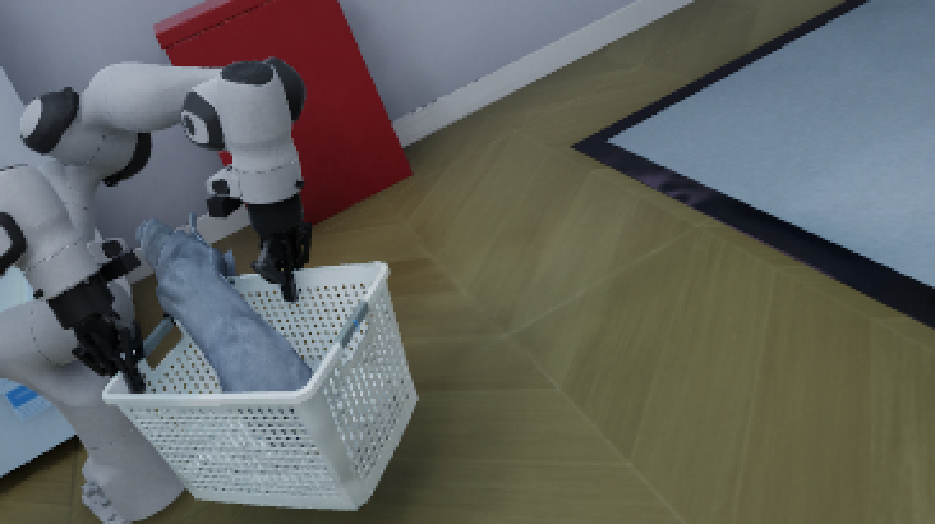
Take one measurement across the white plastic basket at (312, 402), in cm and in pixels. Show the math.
True size ≈ 38.7 cm
Edges: (120, 410), (413, 381)
Size in the image = √((413 - 120)² + (410 - 381)²) = 294 px
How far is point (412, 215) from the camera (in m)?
2.067
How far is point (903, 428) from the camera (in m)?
1.023
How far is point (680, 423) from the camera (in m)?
1.162
